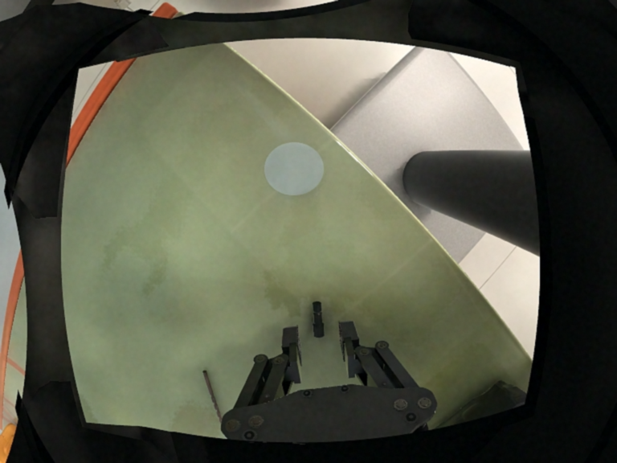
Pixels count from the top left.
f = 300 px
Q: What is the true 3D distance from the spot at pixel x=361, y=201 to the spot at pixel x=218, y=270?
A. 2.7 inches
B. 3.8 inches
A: B
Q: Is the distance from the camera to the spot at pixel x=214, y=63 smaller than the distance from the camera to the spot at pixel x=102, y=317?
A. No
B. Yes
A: B
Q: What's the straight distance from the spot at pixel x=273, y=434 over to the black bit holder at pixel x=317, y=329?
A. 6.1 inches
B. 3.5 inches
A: B
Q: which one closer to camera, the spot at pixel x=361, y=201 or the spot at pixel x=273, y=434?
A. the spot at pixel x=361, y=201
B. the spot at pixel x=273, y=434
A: B
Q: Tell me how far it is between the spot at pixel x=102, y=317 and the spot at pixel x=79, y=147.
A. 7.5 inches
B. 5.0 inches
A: B
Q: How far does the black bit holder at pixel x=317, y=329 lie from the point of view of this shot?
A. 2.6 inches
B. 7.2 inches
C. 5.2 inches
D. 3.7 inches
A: B
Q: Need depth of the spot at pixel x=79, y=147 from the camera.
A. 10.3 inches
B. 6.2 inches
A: B
